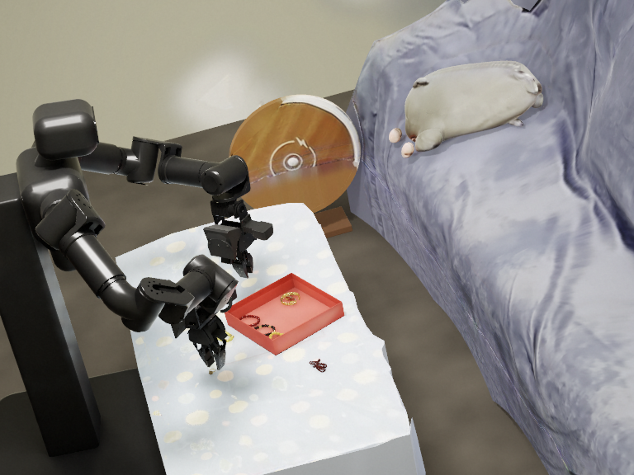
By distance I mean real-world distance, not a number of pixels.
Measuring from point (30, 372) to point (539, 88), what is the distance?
1957mm

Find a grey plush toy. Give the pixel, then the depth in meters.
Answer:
[442,119], 5.203 meters

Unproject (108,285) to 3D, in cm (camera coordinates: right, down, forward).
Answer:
(-49.3, 11.4, 381.5)

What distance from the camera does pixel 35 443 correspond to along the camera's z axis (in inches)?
178.19

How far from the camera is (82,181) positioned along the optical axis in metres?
4.060

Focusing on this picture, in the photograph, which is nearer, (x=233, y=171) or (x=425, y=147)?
(x=233, y=171)

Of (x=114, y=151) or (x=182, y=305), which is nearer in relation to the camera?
(x=182, y=305)

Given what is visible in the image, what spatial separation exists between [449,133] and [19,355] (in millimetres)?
1650

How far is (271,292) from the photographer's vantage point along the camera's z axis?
4.575 m

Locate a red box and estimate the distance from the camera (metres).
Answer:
(319, 313), 4.390 metres

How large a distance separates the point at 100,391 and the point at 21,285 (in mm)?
619

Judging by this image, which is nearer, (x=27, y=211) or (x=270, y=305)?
(x=27, y=211)

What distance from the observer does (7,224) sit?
13.397 ft

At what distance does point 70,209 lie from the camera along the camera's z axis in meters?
3.881

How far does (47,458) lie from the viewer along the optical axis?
175.32 inches

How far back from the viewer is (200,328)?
410.6cm

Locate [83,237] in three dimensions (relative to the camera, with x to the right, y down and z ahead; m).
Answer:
(-0.559, -0.001, 3.867)

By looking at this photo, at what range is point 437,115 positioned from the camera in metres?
5.215

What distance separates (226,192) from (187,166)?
128 millimetres
